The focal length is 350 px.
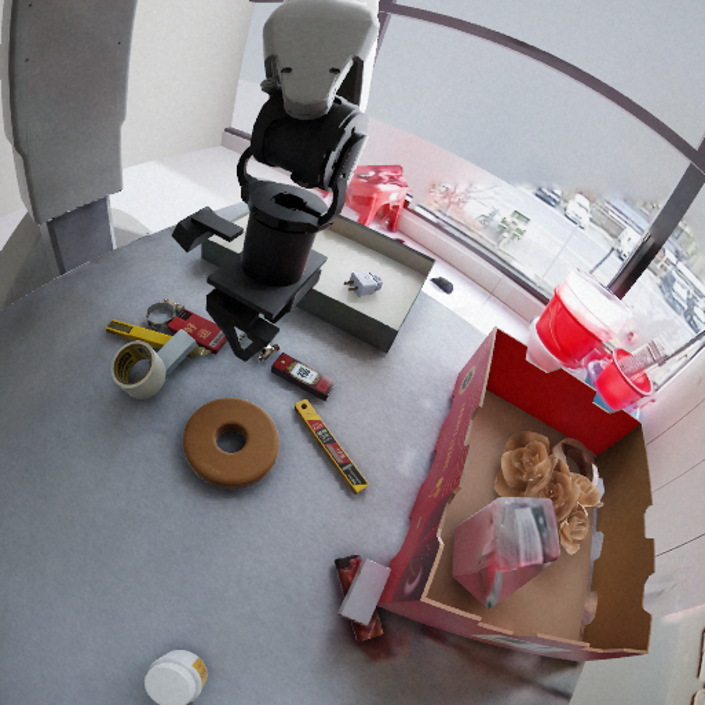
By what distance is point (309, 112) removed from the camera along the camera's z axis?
16.7 cm

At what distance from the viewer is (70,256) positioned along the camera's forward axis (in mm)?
436

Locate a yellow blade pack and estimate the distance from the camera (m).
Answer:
(346, 463), 0.306 m

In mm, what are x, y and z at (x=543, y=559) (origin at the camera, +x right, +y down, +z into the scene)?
(153, 166, 213)

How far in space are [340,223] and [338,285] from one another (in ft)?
0.500

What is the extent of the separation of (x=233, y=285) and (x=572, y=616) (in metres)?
0.470

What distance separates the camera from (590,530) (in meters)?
0.316

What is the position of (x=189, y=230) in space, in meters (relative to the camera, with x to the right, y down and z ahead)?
(-0.147, -0.110, 0.275)

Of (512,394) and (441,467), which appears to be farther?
(512,394)

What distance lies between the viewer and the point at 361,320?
40.6 centimetres

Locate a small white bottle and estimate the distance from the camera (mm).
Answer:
(197, 674), 133 mm

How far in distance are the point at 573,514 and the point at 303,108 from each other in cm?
41.2

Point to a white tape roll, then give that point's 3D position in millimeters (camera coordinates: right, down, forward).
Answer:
(141,391), at (-194, 36, 276)

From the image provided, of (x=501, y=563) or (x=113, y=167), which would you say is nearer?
(x=501, y=563)

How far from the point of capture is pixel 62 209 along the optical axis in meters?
0.362

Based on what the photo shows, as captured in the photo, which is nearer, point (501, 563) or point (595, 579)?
point (501, 563)

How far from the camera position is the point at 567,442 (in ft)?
1.236

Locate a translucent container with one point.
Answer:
(481, 550)

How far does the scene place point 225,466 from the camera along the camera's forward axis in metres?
0.262

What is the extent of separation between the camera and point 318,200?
0.261 m

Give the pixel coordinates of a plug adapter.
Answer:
(366, 287)

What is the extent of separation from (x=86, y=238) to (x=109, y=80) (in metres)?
0.268

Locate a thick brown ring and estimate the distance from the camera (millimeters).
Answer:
[219,461], 263 millimeters
